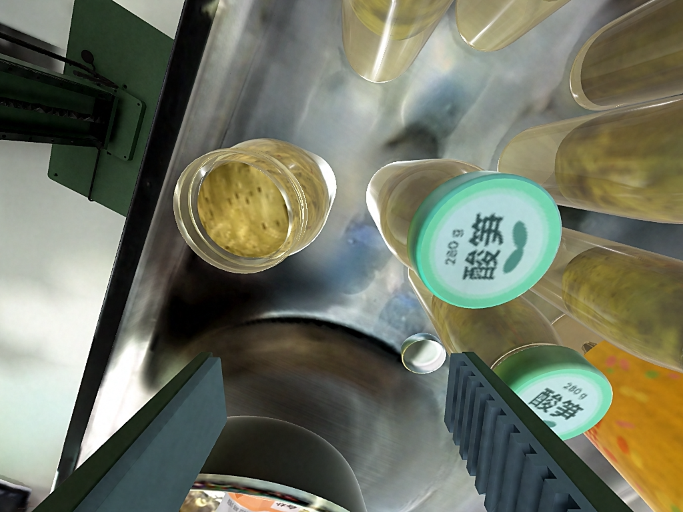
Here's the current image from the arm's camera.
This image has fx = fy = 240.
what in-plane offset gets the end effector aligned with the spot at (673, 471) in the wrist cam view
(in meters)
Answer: 0.226 to the right; 0.120 down
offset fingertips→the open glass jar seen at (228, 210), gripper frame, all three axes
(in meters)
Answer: 0.042 to the left; 0.053 up; 0.030 forward
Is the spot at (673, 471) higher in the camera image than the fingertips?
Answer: no
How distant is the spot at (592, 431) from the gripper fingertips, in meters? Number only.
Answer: 0.297
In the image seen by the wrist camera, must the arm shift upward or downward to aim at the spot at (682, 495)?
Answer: down
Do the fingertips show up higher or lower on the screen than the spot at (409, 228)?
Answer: lower
